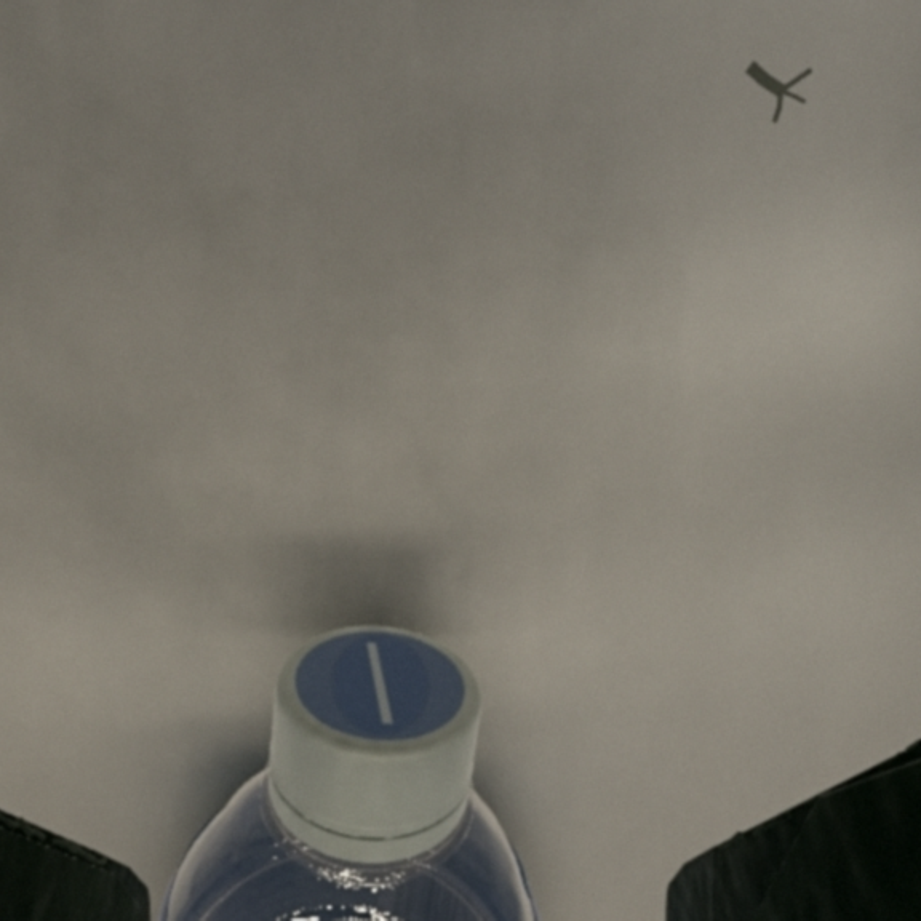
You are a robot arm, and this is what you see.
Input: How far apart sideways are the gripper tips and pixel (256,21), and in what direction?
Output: 22 mm to the left
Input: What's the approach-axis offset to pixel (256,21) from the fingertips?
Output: 34 mm
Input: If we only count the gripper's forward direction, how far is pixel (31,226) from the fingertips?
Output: 41 mm
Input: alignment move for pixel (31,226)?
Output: 60 mm to the left, then 79 mm up
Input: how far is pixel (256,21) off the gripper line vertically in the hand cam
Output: 107 mm up
